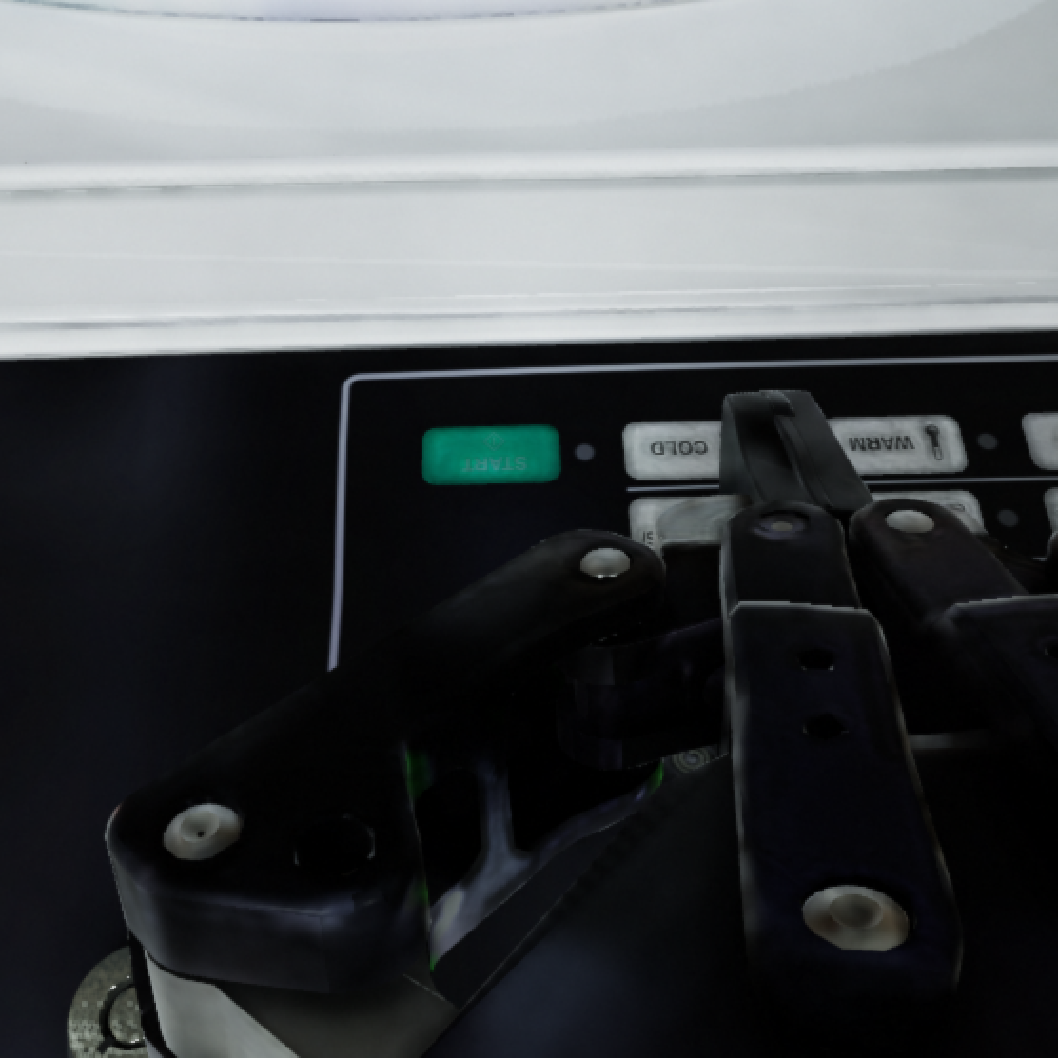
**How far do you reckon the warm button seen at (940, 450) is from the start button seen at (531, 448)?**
0.069 m

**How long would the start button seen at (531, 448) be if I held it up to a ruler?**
0.023 m

